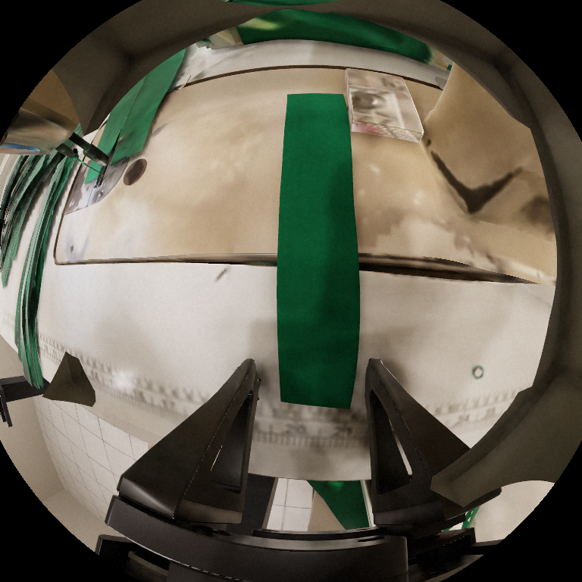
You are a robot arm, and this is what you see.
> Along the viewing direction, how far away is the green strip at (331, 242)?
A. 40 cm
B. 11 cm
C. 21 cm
B
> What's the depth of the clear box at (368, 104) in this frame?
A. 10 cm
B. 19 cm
A
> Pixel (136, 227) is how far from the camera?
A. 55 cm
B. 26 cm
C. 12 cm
C
